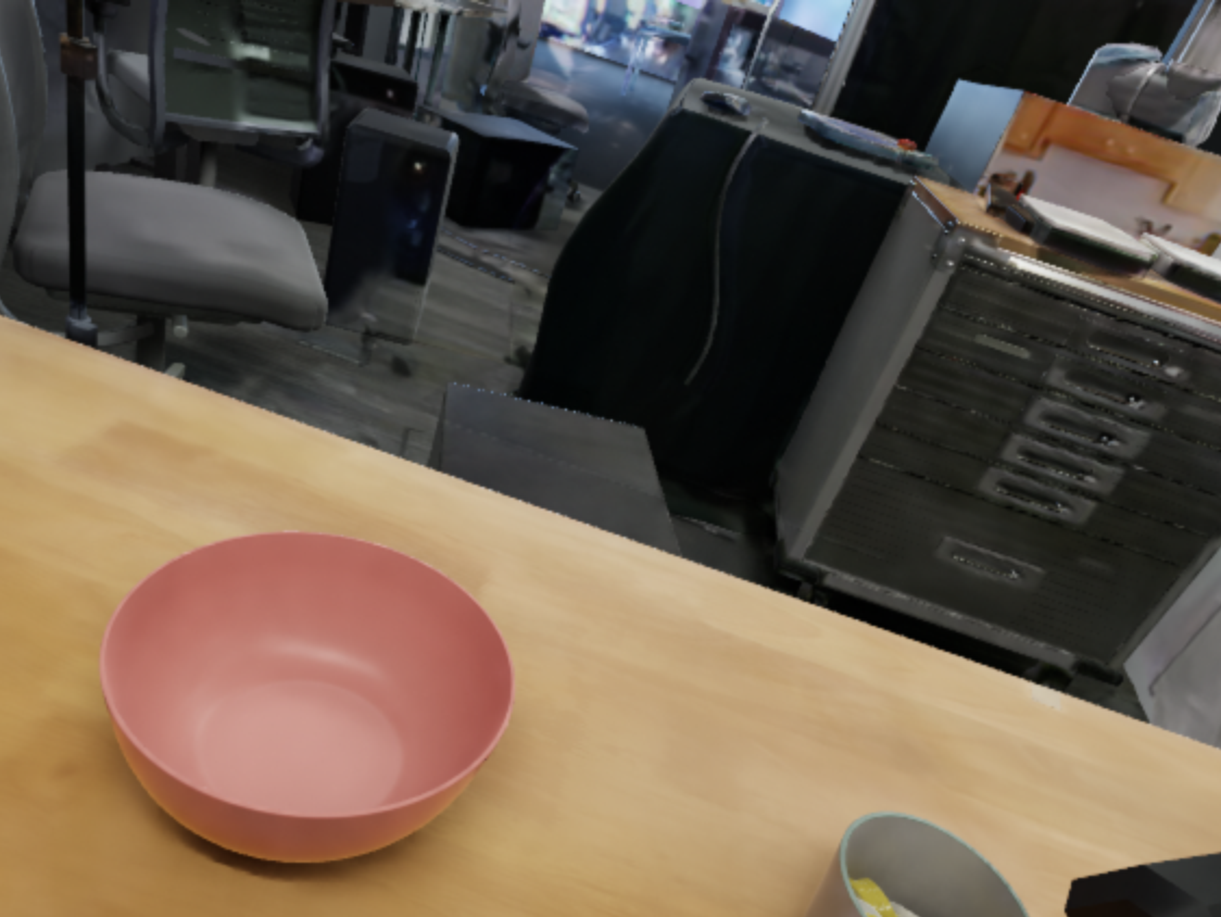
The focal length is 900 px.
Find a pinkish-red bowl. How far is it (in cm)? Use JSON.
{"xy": [348, 668], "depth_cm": 46.0}
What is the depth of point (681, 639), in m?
0.571
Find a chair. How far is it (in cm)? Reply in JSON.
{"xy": [218, 274], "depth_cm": 139.0}
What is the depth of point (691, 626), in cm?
58.6
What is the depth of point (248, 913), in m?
0.348
